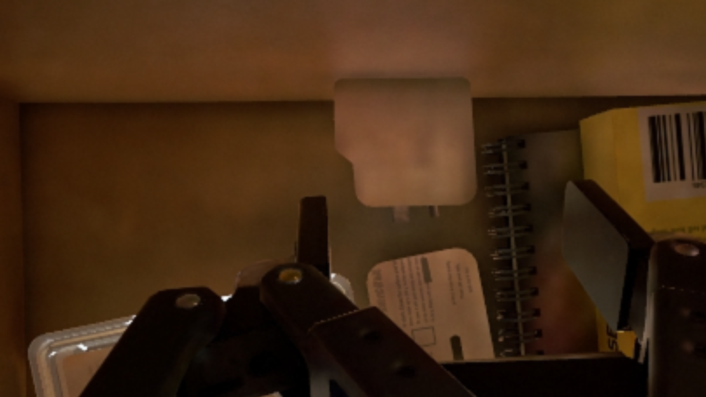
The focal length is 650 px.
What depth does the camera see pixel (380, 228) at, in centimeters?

26.8 centimeters.

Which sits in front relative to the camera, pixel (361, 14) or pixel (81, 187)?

Pixel (361, 14).

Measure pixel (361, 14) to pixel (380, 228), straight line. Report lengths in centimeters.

12.2 centimeters.

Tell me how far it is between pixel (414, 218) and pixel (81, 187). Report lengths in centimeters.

13.6 centimeters.

